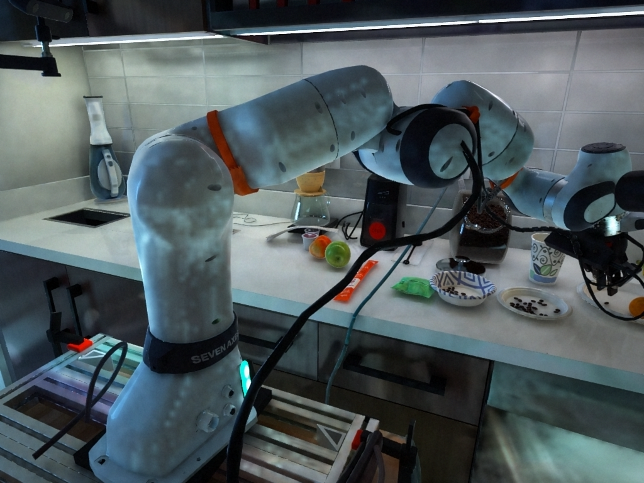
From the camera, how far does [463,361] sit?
827 mm

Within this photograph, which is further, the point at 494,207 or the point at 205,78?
the point at 205,78

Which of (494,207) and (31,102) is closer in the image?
(494,207)

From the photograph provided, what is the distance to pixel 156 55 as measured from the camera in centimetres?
157.1

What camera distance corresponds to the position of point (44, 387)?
64.3 centimetres

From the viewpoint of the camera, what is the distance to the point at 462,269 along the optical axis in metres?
1.06

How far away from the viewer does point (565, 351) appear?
75.3 cm

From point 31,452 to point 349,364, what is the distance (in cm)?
57.5

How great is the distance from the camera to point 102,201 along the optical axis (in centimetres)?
173.7

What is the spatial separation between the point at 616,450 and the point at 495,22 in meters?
1.05

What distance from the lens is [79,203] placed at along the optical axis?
5.738 ft

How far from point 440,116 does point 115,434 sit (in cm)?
55.2

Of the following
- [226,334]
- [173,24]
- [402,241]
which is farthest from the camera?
[173,24]

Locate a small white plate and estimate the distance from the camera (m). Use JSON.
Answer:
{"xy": [528, 295], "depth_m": 0.960}

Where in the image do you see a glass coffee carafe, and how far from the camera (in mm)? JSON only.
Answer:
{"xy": [301, 212], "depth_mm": 1347}

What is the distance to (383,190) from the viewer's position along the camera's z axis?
3.904ft

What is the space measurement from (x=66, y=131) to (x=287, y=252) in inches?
46.69

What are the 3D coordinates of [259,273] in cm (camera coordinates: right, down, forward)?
(-16.7, 8.6, 107.0)

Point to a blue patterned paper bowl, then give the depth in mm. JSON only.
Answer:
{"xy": [443, 280], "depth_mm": 991}

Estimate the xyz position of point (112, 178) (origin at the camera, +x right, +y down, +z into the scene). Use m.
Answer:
(-0.884, -0.267, 1.695)
